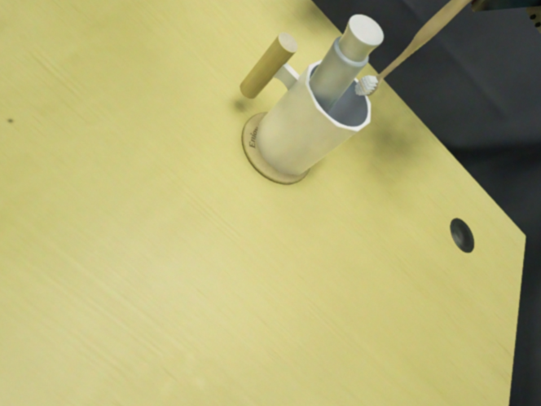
Find which of the white toothpaste tube at (336, 79) and point (335, 210) lies farther from the camera.

Point (335, 210) is deeper.

How far apart are the white mug at (304, 130) and the round coaster at (248, 129) in real space, point to point?

Approximately 8.8 cm.

Is the gap between the camera and the round coaster at (248, 129) smaller than 20 cm?

no

Less than 10 cm from the camera: is that where the wooden toothbrush at (374, 81) is?

no

Between the wooden toothbrush at (374, 81) and the white toothpaste tube at (336, 79), how far is it?

Around 5.1 cm.

For this image, determine the depth of the white mug at (304, 130).

The white mug at (304, 130) sits about 34.2 cm away.

Checking: how far is point (250, 81) from my camera right now?

Estimated at 36.5 cm.

How far does point (233, 356) lie from the point of view of this shot?

It's about 30.7 cm away.

